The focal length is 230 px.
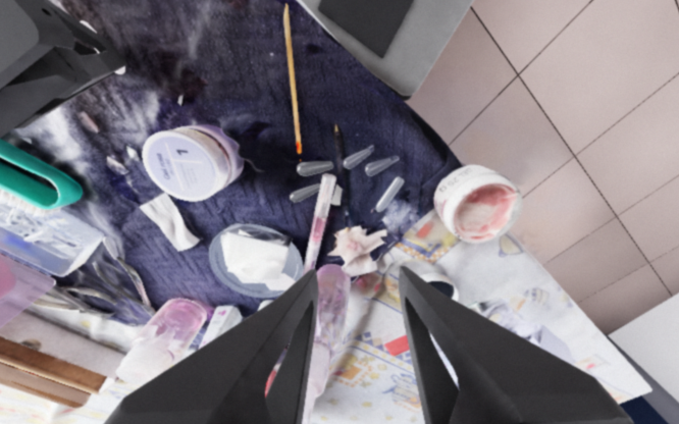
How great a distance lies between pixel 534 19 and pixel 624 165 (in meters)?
0.757

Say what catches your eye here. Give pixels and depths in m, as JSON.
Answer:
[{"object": "pink cuticle oil pen", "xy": [309, 265], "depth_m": 0.250}, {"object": "green nail brush", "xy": [68, 190], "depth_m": 0.228}]

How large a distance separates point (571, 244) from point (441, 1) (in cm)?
128.0

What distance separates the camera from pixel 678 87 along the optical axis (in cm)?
75.4

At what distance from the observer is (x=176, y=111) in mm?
206

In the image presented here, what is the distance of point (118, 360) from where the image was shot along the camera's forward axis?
349 millimetres

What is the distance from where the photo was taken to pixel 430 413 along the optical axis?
0.072 meters

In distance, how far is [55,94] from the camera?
0.434ft

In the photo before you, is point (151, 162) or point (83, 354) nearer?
point (151, 162)

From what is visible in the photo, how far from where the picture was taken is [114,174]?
23.3 cm

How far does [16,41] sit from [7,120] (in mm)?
62

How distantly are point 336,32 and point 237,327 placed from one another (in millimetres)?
761

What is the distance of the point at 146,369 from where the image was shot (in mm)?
235

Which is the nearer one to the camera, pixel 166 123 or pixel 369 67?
pixel 166 123

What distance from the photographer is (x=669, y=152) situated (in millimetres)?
848

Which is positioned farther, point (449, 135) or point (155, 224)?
point (449, 135)

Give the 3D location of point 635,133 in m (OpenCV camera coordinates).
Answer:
(1.221, -0.324, 0.830)

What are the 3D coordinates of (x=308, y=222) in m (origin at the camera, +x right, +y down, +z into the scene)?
(-0.029, 0.012, 0.242)
